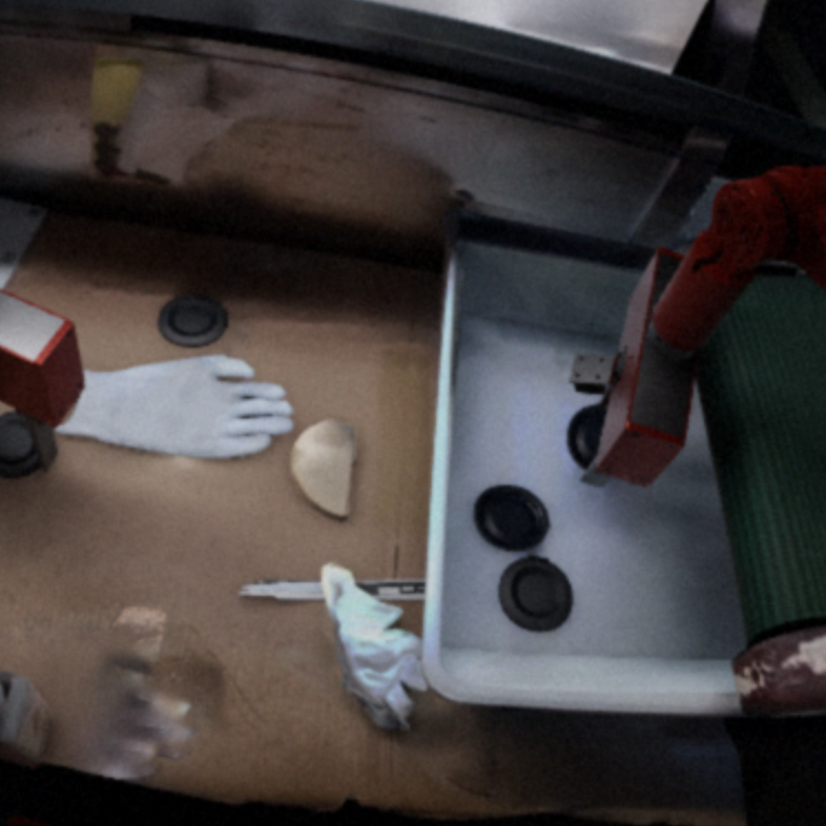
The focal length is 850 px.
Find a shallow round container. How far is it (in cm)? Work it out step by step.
Position in the image: (528, 592)
Opposite edges: (508, 567), (564, 623)
Size in the image = √((564 - 508)² + (623 - 567)²) = 79 px
Real size ≈ 6.6 cm
Depth = focal length × real size / size in the image = 850 × 6.6 / 79 = 71.0 cm
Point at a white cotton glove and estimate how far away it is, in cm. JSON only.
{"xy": [209, 415], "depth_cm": 69.3}
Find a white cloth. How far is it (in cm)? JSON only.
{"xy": [368, 649], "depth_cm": 58.9}
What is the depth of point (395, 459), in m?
0.74
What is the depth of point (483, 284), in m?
0.82
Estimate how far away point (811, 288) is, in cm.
69.9
